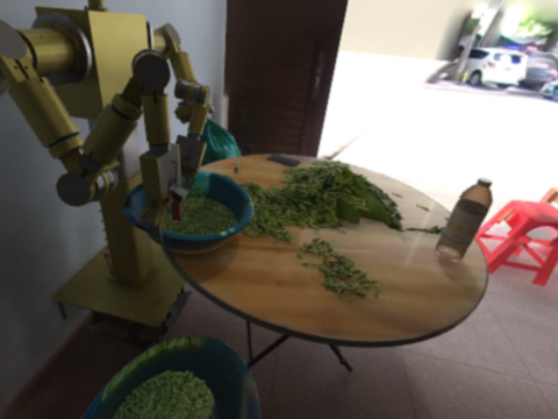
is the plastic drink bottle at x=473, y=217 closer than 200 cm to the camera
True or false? true
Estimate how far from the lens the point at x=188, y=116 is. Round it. It's roughly 126 cm from the lens.
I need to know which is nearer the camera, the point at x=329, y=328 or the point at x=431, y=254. The point at x=329, y=328 is closer to the camera.
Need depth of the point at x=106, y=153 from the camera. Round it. Maybe 59 cm.
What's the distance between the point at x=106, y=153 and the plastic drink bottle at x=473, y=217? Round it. 99 cm or so.
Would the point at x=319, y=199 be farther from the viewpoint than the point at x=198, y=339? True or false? true
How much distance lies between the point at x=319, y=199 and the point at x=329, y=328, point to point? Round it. About 55 cm, straight-line.
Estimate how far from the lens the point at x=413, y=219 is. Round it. 128 cm from the camera.
